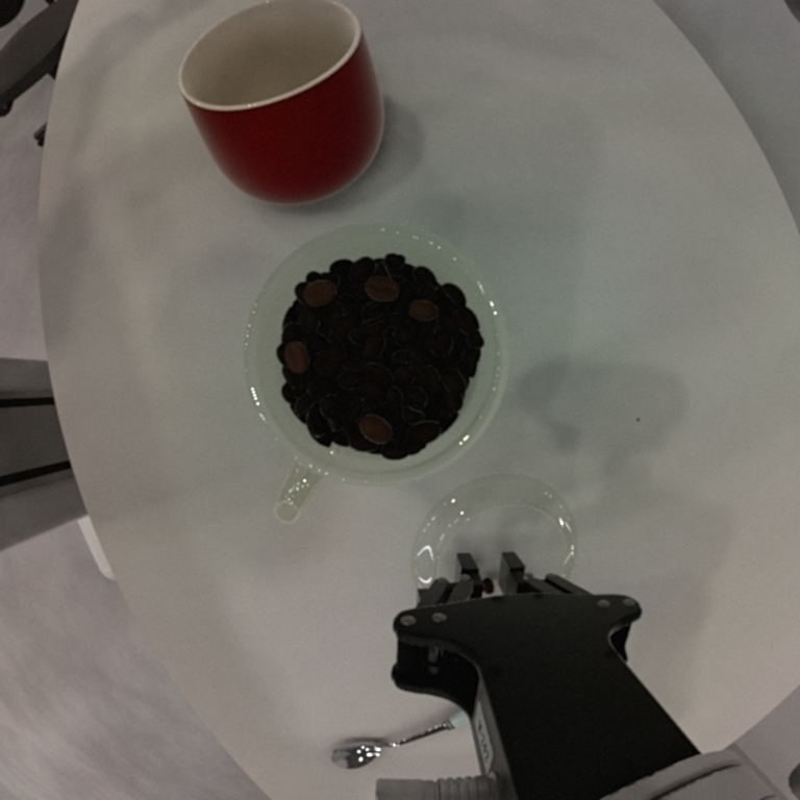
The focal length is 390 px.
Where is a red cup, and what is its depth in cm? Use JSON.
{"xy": [273, 66], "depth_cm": 15.4}
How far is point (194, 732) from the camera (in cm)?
95.4
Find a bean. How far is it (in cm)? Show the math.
Position in the image: (383, 431)
Edge pixels: (363, 416), (387, 440)
Size in the image = sqrt((387 - 363)**2 + (440 - 416)**2) = 34 px
Physical size ~ 1.1 cm
Depth = focal length * physical size / size in the image = 390 * 1.1 / 34 = 12.6 cm
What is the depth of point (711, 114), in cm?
19.2
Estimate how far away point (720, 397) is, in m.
0.197
